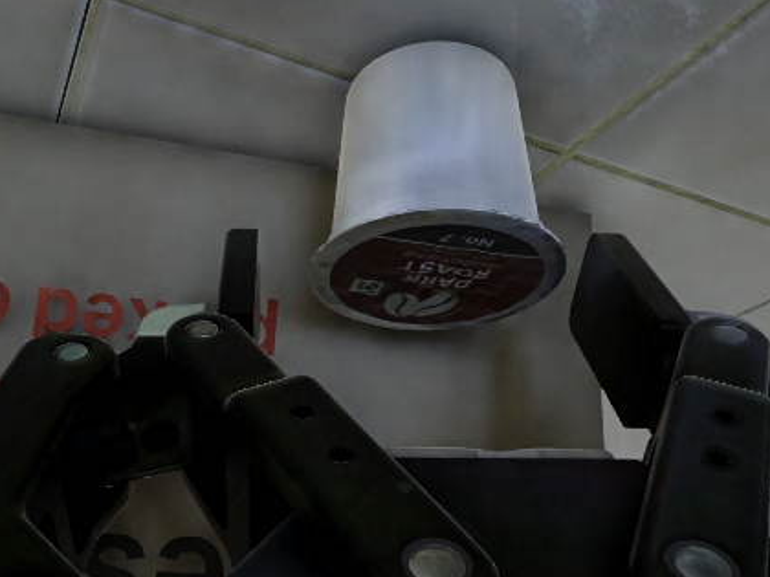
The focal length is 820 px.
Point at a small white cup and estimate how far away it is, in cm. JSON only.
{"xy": [402, 198], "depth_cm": 14.6}
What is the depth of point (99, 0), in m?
0.156
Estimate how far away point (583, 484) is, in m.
0.098
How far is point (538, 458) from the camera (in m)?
0.102
